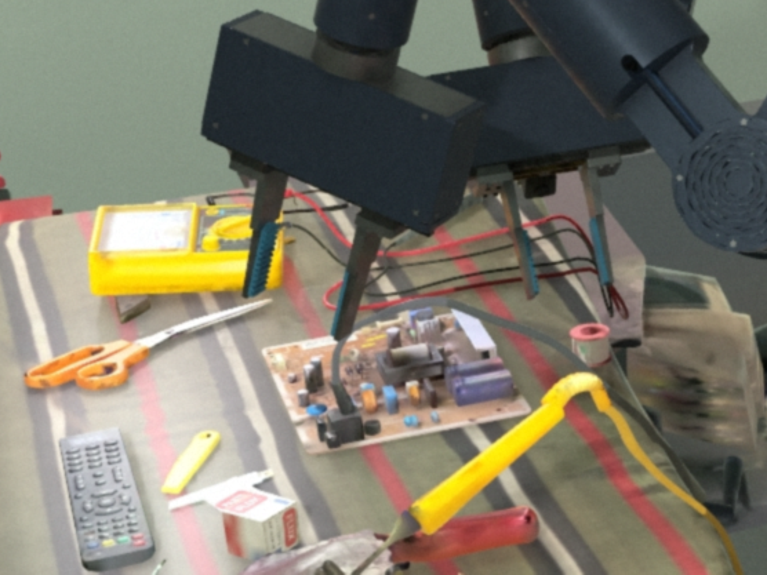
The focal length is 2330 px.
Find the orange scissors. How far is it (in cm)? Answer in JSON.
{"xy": [116, 359], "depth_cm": 177.0}
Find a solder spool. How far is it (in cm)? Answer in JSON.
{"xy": [595, 356], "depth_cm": 167.3}
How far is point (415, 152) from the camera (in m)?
1.34
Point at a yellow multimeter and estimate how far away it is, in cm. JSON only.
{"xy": [181, 237], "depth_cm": 189.6}
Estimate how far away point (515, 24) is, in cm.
170.9
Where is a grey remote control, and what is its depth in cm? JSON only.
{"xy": [105, 486], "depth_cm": 155.2}
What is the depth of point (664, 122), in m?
1.27
